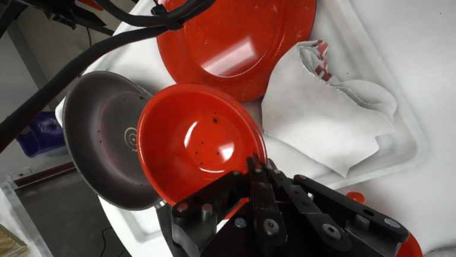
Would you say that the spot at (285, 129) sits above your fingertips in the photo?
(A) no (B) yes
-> B
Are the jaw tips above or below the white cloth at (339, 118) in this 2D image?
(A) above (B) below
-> B
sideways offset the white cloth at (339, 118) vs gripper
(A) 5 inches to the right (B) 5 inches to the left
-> A
